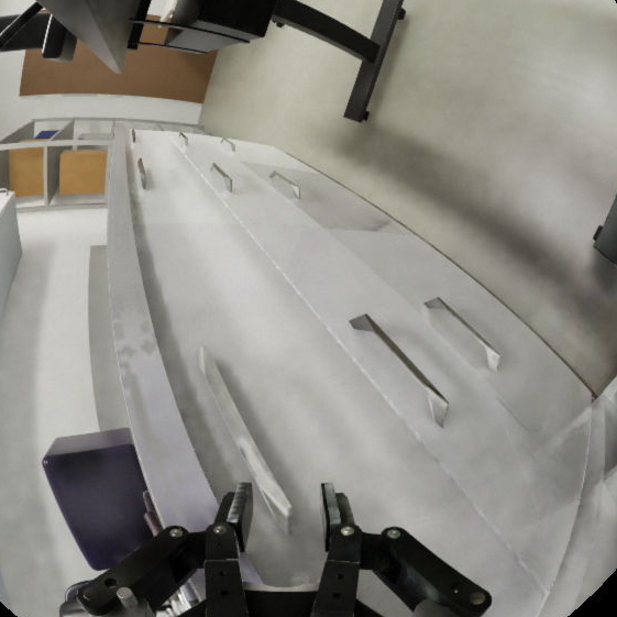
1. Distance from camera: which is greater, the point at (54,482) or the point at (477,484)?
point at (54,482)
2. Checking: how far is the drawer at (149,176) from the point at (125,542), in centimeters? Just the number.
77.4
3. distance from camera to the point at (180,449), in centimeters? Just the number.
16.1
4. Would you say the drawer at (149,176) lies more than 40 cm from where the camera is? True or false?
True
